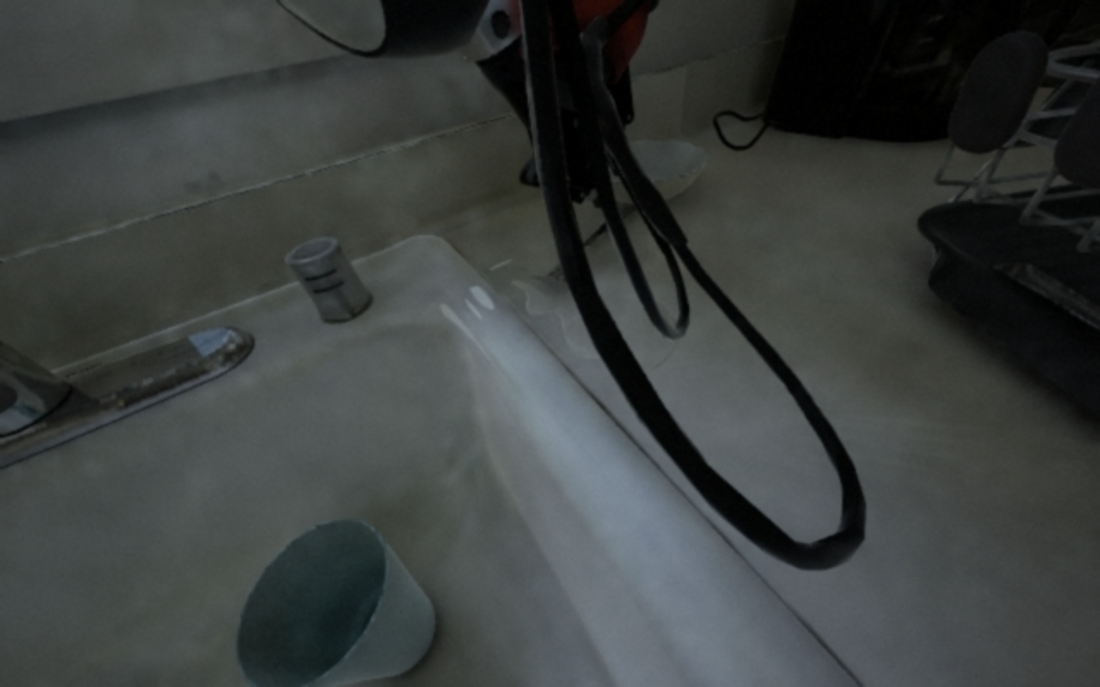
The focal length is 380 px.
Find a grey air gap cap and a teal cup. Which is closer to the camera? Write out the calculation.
Grey air gap cap: pixel (330, 263), depth ≈ 28.4 cm
Teal cup: pixel (294, 612), depth ≈ 25.8 cm
Compare the depths: 25.8 < 28.4
Closer: teal cup
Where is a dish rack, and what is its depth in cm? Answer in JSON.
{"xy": [1063, 251], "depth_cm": 24.4}
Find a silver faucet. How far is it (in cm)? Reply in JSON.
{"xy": [98, 404], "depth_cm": 25.4}
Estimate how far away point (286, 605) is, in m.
0.25
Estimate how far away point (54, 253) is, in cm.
30.2
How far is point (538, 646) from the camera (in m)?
0.29
